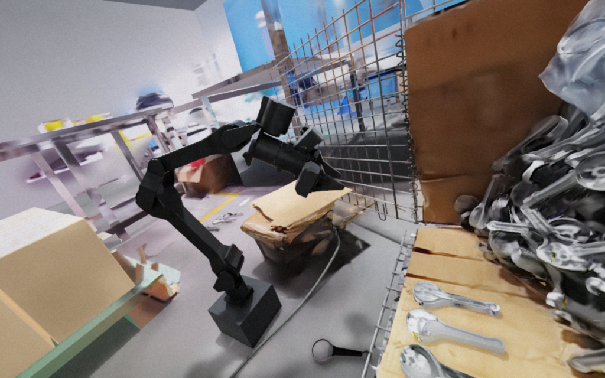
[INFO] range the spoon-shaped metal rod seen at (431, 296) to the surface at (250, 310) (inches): 17.6
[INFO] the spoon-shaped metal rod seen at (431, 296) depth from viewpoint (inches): 18.7
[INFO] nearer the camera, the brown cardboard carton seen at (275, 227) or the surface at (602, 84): surface at (602, 84)
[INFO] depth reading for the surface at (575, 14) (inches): 15.9
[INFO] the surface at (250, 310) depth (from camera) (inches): 24.6
